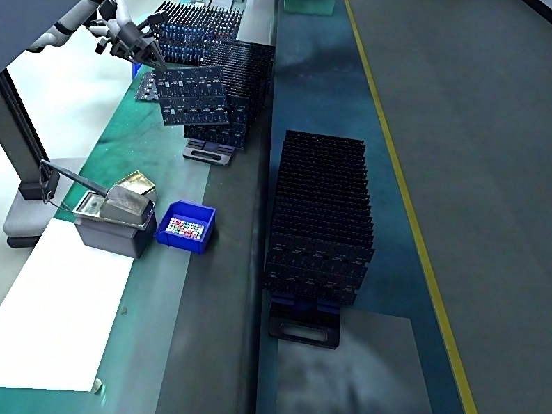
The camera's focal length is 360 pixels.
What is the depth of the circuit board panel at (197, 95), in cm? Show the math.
Physical size ≈ 20.0 cm
Edges: (158, 98), (226, 94)
Apparent size = √((226 - 158)² + (98 - 94)²) = 68 px
Depth = focal length · physical size / apparent size = 360 · 20.0 / 68 = 105.9 cm
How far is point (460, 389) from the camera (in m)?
1.354
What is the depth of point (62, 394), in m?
0.658
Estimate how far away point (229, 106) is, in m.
1.060
